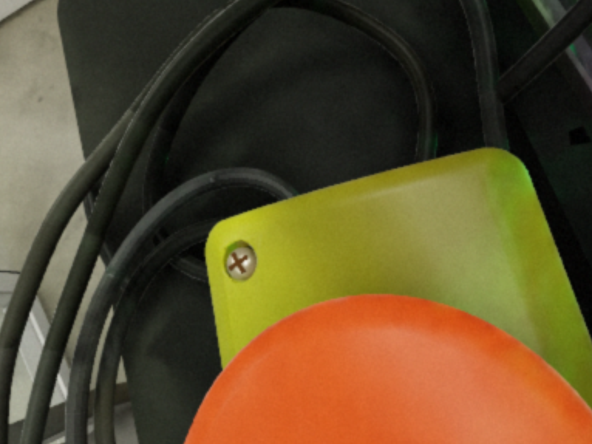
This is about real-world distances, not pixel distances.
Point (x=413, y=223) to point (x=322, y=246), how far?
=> The distance is about 1.7 cm.
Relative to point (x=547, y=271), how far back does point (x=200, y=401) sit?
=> Point (x=200, y=401) is farther by 6.9 cm.
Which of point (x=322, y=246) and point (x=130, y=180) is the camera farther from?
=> Looks like point (x=130, y=180).
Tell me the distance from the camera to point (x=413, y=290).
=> Depth: 7.2 cm.
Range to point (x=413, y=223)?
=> 7.4 cm or so.
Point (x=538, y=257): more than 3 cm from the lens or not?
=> yes
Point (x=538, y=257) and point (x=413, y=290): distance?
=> Best guess: 2.2 cm.
